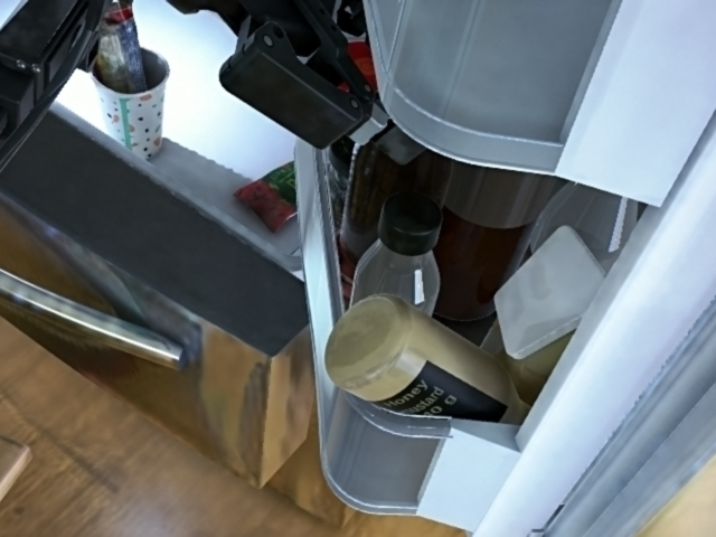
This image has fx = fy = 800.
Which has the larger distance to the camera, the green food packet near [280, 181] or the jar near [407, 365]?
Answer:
The green food packet
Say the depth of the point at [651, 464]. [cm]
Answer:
36.2 cm
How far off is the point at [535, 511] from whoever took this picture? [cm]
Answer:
45.2 cm
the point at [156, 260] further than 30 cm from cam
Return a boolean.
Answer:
True
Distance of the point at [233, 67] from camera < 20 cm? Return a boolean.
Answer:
False
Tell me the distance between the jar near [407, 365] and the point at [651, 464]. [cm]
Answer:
11.8 cm
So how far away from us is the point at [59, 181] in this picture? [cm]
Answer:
71.1 cm
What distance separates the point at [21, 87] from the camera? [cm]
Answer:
33.8 cm
